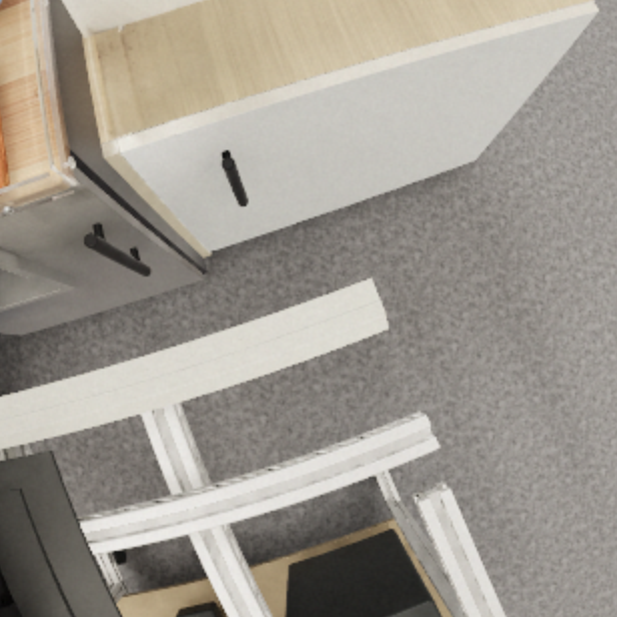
Checking the spot at <599, 153> against the kitchen cabinet at <447, 113>, the one with less depth is the kitchen cabinet at <447, 113>.
The distance from the spot at <153, 275> to the kitchen cabinet at <447, 113> is 42.0 centimetres.
Measured from the camera, the spot at <397, 309> is 90.1 centimetres away.
The vector from the spot at <27, 151> to the spot at <599, 153> has a length of 95.7 centimetres.
The segment joining the spot at <397, 309> and the spot at <91, 609> has a length of 69.6 centimetres.
Out of the spot at <389, 257> and the spot at <377, 587>, the one further from the camera is the spot at <389, 257>.
The spot at <153, 275> lies at roughly 72.5 centimetres from the camera.
Measured point to point, the spot at <377, 587> and the spot at <389, 257> are 51.0 centimetres apart.
